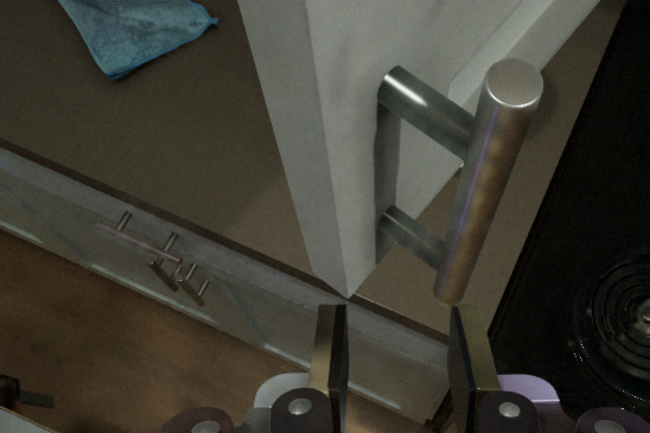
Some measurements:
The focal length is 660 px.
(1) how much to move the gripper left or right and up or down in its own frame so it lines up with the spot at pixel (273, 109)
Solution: It's 30 millimeters to the left and 58 millimeters up in the gripper's frame.
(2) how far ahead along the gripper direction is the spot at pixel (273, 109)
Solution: 8 millimeters in the pointing direction.
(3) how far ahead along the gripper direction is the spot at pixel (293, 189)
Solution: 34 millimeters in the pointing direction.
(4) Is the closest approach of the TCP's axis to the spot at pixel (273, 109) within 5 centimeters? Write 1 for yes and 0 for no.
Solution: 0
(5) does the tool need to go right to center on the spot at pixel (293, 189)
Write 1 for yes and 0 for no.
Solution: 0
